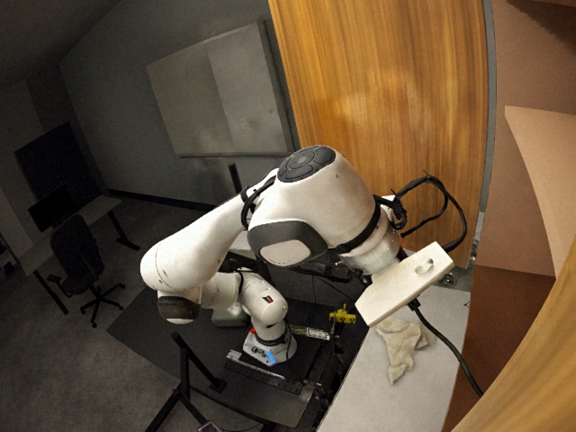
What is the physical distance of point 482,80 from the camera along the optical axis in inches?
14.91

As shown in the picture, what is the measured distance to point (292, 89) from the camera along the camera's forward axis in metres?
0.681

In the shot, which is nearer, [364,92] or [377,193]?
[364,92]

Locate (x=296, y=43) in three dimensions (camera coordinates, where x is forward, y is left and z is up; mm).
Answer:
(593, -19, 389)

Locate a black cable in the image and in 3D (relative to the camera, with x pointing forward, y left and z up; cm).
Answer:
(455, 350), at (37.7, -26.0, -20.8)

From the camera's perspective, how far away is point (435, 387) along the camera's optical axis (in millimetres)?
797

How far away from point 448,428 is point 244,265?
1.677 m

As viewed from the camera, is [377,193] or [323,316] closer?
[377,193]

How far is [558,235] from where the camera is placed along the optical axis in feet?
0.469

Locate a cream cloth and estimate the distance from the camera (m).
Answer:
(391, 331), 1.027 m

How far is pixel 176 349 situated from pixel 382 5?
4.798 ft

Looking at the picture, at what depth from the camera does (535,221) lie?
44.6cm

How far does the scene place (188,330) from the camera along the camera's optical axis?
4.333 ft

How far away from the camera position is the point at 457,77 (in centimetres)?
40.8

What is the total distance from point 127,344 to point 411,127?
1566mm

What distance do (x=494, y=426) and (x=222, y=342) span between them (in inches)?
51.03

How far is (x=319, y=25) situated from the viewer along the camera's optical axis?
0.529 metres

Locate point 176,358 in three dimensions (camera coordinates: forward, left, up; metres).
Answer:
(1.186, 0.508, -0.653)

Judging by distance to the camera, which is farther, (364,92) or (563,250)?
(364,92)
